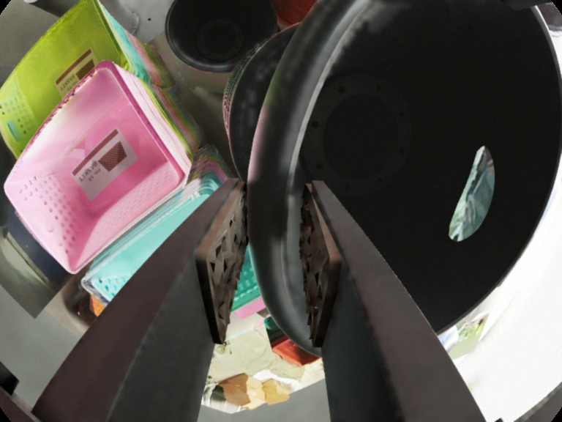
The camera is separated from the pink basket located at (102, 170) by three hundred one millimetres.
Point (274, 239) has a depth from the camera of seventy-seven millimetres.
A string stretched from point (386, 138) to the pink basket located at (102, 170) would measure four hundred eighteen millimetres.
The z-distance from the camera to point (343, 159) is two hundred sixty-six millimetres.
